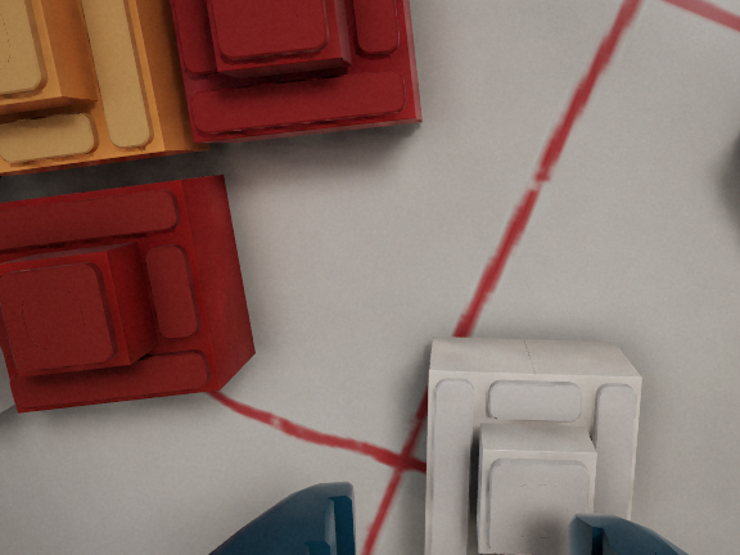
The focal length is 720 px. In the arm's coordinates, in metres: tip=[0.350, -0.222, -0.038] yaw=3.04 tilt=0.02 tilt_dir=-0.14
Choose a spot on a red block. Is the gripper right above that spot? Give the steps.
Red block: at (167, 257)
Where the gripper would land: (455, 454)
Gap right in the image ≈ -0.041 m
Gap up in the image ≈ 0.030 m
Image right, in the arm's axes = (cos(yaw), sin(yaw)) = (cos(3.04), sin(3.04)) = (-0.995, 0.101)
Image up, in the arm's axes = (-sin(yaw), cos(yaw)) = (-0.101, -0.995)
Move = gap right × image right + gap up × image up = -0.041 × (-0.995, 0.101) + 0.030 × (-0.101, -0.995) = (0.038, -0.034) m
Target = tip + move = (0.350, -0.222) + (0.038, -0.034) = (0.388, -0.256) m
Distance to move = √(0.038² + (-0.034)²) = 0.051 m
Lined up (within 0.02 m)? 0.051 ≥ 0.02, so no
